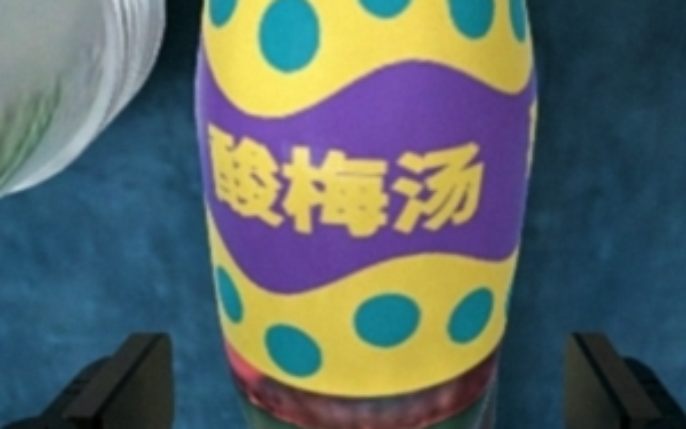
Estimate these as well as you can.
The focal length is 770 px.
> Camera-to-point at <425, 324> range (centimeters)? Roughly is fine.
13 cm.
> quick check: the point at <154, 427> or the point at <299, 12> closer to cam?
The point at <299, 12>.
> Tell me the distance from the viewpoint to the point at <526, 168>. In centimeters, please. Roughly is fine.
14 cm.
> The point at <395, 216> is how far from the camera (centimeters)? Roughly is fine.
12 cm.
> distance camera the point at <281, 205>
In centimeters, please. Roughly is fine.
12 cm.
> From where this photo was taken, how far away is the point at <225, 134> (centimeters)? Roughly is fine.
12 cm.
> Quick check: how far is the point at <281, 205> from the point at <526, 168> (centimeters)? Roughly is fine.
5 cm.
